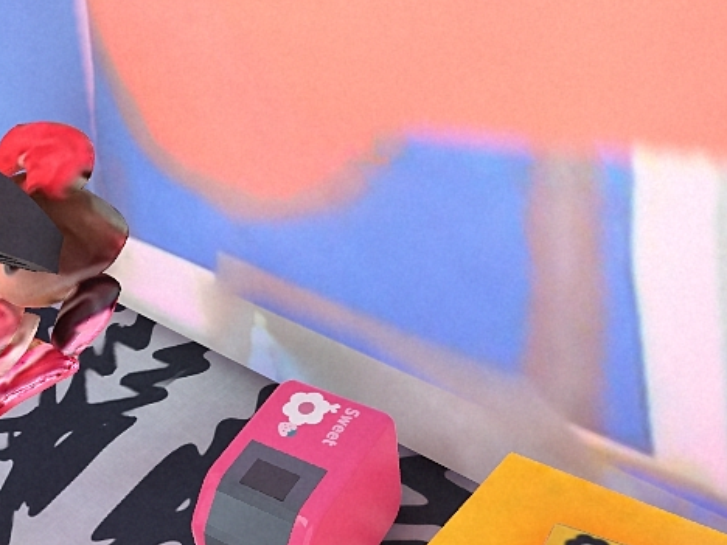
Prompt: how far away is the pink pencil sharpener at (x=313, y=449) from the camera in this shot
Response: 16.0 inches.

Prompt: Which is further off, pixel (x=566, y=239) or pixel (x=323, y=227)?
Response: Pixel (x=323, y=227) is the more distant one.

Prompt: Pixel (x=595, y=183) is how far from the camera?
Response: Looks like 14.7 inches.

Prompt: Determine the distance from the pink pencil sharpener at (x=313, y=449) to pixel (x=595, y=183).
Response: It comes to 5.8 inches.

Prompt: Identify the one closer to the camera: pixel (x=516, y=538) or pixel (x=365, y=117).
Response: Pixel (x=516, y=538) is nearer the lens.

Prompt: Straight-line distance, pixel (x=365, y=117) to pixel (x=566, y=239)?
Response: About 3.8 inches apart.

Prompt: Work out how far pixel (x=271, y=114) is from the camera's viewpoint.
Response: Maybe 17.9 inches.

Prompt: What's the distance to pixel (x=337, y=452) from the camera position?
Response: Close to 15.9 inches.

